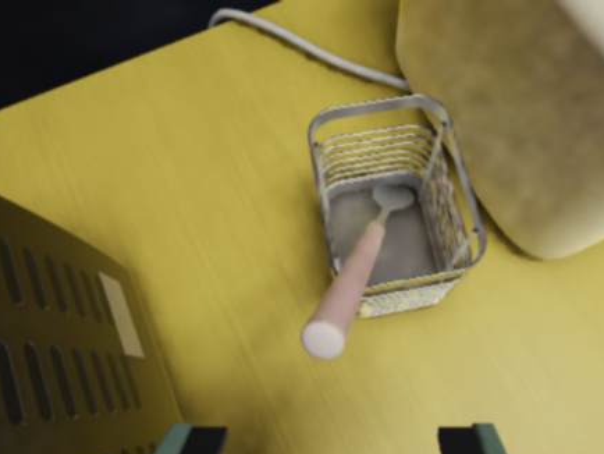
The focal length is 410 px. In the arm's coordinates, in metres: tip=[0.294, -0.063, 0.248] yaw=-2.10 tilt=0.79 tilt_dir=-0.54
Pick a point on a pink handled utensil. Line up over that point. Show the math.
Pink handled utensil: at (320, 343)
Going straight down, the gripper lands at: (351, 412)
Offset right in the picture ≈ -0.007 m
Offset up in the picture ≈ 0.027 m
Picture right, in the arm's axes = (cos(yaw), sin(yaw)) = (cos(-2.10), sin(-2.10)) = (-0.505, -0.863)
Picture up, in the arm's axes = (-sin(yaw), cos(yaw)) = (0.863, -0.505)
Move = offset right × picture right + offset up × picture up = -0.007 × (-0.505, -0.863) + 0.027 × (0.863, -0.505) = (0.027, -0.008) m
Goal = tip + move = (0.294, -0.063) + (0.027, -0.008) = (0.321, -0.071) m
Distance to move = √(0.027² + (-0.008)²) = 0.028 m
Lined up before the move (within 0.02 m)? 0.028 ≥ 0.02, so no
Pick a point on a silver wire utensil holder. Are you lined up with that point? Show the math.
Silver wire utensil holder: at (404, 270)
Going straight down, the gripper lands at: (351, 412)
Offset right in the picture ≈ 0.036 m
Offset up in the picture ≈ 0.091 m
Picture right, in the arm's axes = (cos(yaw), sin(yaw)) = (cos(-2.10), sin(-2.10)) = (-0.505, -0.863)
Picture up, in the arm's axes = (-sin(yaw), cos(yaw)) = (0.863, -0.505)
Move = offset right × picture right + offset up × picture up = 0.036 × (-0.505, -0.863) + 0.091 × (0.863, -0.505) = (0.060, -0.077) m
Goal = tip + move = (0.294, -0.063) + (0.060, -0.077) = (0.354, -0.140) m
Distance to move = √(0.060² + (-0.077)²) = 0.098 m
Lined up (within 0.02 m)? 0.098 ≥ 0.02, so no
